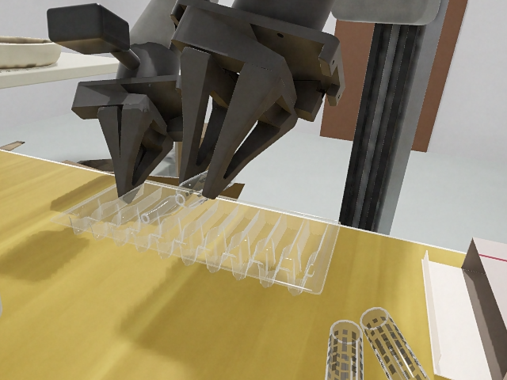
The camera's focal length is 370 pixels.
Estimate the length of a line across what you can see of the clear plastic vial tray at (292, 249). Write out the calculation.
Actual size ≈ 19.3 cm
Opposite edges: (84, 200), (330, 262)
Apparent size = √((330 - 84)² + (262 - 200)²) = 254 px
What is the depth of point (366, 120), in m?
0.807
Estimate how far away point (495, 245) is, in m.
0.247
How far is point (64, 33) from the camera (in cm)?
25.1
